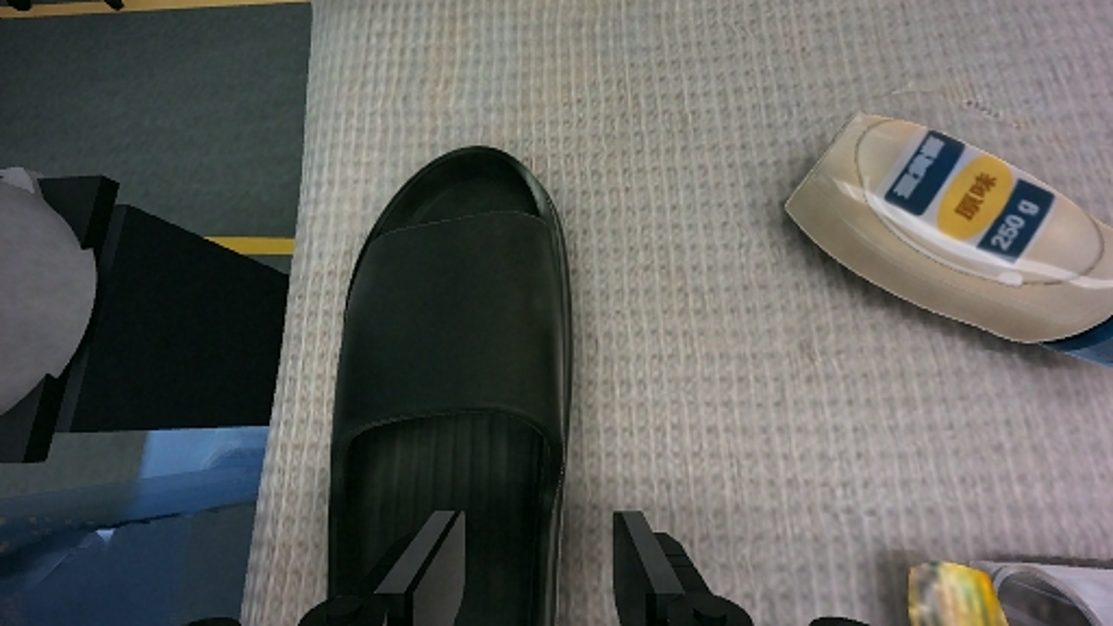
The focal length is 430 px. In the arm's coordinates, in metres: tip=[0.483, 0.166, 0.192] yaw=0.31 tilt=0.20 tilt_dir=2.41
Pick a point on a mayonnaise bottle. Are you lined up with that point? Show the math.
Mayonnaise bottle: pixel (955, 251)
Spot straight below the gripper: (569, 488)
Error right in the picture: about 0.158 m
Error up in the picture: about 0.097 m
Picture right, in the arm's axes = (cos(yaw), sin(yaw)) = (cos(0.31), sin(0.31)) = (0.952, 0.305)
Picture up, in the arm's axes = (-sin(yaw), cos(yaw)) = (-0.305, 0.952)
Move = error right * picture right + error up * picture up = 0.158 * (0.952, 0.305) + 0.097 * (-0.305, 0.952) = (0.121, 0.141) m
Target = tip + move = (0.483, 0.166) + (0.121, 0.141) = (0.604, 0.307) m
Length of the move = sqrt(0.121^2 + 0.141^2) = 0.186 m
Lined up (within 0.02 m)? 0.186 >= 0.02, so no
